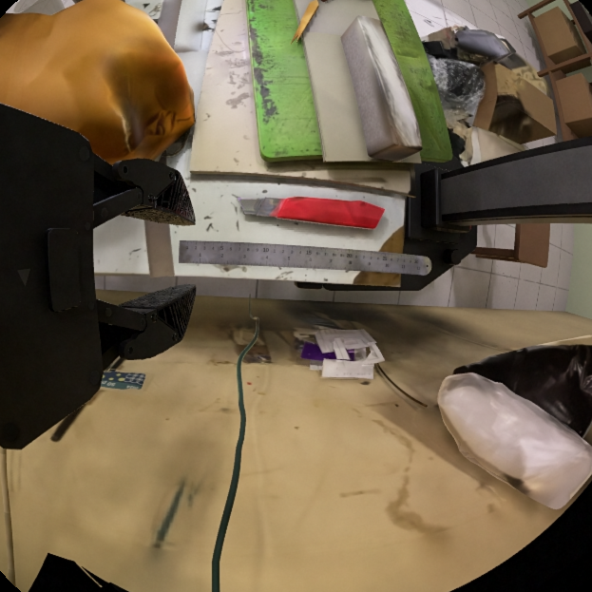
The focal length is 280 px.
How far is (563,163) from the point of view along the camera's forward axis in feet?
0.989

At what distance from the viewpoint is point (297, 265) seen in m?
0.324

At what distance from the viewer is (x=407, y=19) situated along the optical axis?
0.267 meters

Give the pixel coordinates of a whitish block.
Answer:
(392, 103)

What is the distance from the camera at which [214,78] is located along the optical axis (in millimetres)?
256

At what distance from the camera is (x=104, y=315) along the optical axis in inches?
3.54

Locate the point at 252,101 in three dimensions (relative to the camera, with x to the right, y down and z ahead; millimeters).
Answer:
(-52, -228, 271)

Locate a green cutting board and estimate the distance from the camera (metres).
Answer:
(269,35), 0.242 metres

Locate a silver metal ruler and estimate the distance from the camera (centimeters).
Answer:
[345, 256], 33.2 centimeters

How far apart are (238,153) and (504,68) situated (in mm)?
1499

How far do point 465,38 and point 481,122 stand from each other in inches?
18.47

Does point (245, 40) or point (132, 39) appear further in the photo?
point (245, 40)

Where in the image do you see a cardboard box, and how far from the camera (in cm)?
(532, 114), 81.1 cm

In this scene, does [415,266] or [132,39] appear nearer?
[132,39]

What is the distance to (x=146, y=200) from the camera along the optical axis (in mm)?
114

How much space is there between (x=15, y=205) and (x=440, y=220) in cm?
84.0

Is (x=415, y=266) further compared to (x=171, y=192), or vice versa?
(x=415, y=266)

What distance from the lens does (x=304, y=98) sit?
0.267 m

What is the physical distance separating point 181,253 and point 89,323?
24.5 cm

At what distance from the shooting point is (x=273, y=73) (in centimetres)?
25.4

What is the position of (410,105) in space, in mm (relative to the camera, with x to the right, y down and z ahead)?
(122, -203, 234)
